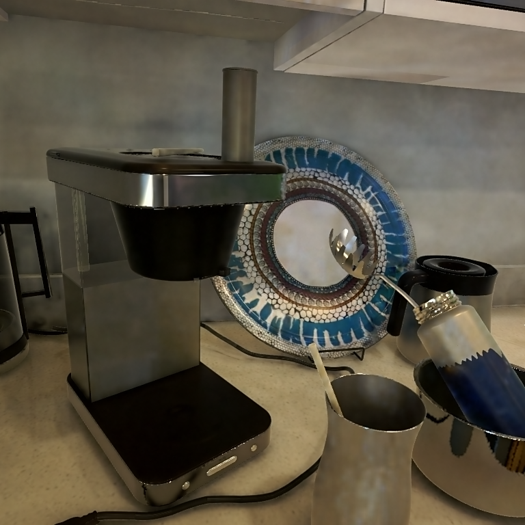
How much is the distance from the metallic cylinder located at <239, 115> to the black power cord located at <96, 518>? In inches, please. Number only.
15.6
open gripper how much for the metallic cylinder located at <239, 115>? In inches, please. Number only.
1.2
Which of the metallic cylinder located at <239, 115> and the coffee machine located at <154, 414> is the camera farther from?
coffee machine
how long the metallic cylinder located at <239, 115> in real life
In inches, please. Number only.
3.2
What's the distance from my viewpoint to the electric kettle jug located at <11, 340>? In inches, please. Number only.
25.7
